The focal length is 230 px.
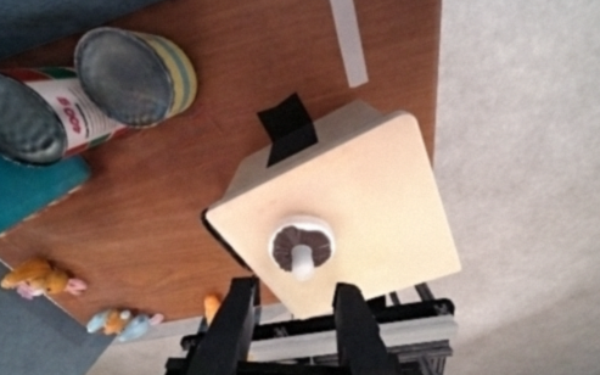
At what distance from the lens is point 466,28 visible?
74.8cm

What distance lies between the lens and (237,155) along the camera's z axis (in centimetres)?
24.6

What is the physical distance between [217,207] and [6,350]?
1.584ft

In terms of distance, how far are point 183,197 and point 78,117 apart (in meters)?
0.129

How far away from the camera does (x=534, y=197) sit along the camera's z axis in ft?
3.538

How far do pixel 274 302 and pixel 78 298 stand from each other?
0.316 meters

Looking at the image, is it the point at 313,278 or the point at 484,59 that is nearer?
the point at 313,278

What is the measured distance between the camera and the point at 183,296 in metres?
0.361

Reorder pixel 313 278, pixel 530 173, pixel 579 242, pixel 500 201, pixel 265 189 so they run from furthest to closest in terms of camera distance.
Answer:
pixel 579 242 → pixel 500 201 → pixel 530 173 → pixel 313 278 → pixel 265 189

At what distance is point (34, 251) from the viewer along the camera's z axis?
1.006ft

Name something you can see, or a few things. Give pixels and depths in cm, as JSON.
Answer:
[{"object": "light blue plush toy", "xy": [134, 330], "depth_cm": 35.8}, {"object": "toy bunny", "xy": [44, 278], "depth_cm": 30.2}]

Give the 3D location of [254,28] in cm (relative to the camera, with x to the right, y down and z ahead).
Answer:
(-3.9, -13.2, 19.2)

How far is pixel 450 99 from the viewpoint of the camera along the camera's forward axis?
85.3cm

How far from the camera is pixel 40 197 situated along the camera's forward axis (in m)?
0.183

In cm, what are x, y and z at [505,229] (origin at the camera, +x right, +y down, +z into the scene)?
(102.6, 21.2, 116.9)

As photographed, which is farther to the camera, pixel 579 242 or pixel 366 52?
pixel 579 242

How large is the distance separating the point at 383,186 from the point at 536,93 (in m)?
1.113

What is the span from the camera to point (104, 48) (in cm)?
15.1
